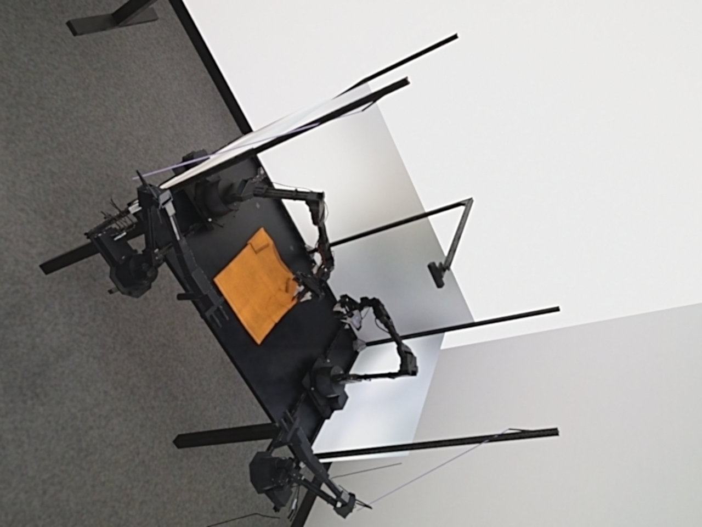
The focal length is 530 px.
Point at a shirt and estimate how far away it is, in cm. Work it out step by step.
Position in the image: (257, 286)
Opposite edges: (238, 254), (281, 317)
Span in the image = √((281 - 238)² + (317 - 254)²) = 76 px
Actual span ≈ 31.7 cm
Distance from the camera = focal length × actual span / span in the image = 530 × 31.7 / 76 = 221.1 cm
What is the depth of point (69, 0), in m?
2.65
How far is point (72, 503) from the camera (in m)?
2.07
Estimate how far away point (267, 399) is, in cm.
206.6
